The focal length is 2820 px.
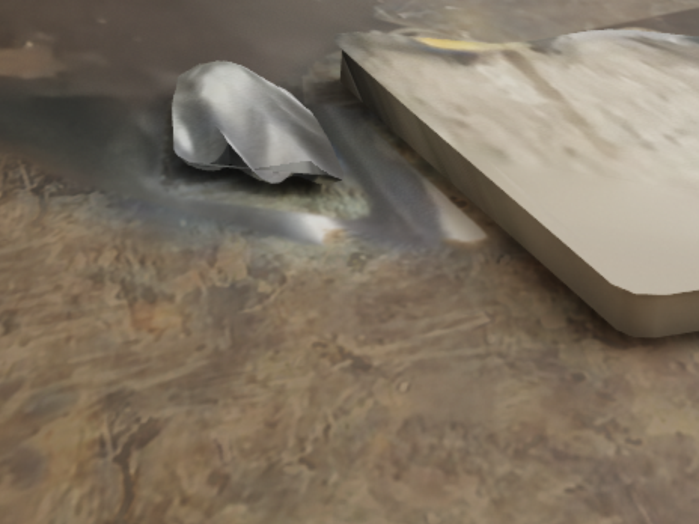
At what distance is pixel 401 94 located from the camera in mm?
1138

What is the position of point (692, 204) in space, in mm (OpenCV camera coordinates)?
(127, -22, 1048)

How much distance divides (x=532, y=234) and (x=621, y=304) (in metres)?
0.07

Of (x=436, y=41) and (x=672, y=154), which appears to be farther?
(x=436, y=41)

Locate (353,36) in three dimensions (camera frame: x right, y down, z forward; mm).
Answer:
(2, -96, 1198)

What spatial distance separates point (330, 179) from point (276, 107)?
0.05 metres

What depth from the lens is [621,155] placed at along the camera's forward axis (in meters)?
1.09

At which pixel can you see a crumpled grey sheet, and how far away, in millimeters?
[232,125], 1112 millimeters

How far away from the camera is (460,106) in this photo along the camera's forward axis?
1129 mm

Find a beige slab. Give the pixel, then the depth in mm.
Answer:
(607, 139), 1105 mm

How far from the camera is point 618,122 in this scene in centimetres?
112.2

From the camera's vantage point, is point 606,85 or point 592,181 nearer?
point 592,181

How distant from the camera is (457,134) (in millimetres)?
1100

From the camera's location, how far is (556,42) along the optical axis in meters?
1.21

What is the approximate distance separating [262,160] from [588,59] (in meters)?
0.17

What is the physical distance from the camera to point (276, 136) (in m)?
1.10

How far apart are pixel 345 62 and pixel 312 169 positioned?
0.387 ft

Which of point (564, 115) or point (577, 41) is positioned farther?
point (577, 41)

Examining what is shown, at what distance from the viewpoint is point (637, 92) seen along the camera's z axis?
1.16 m
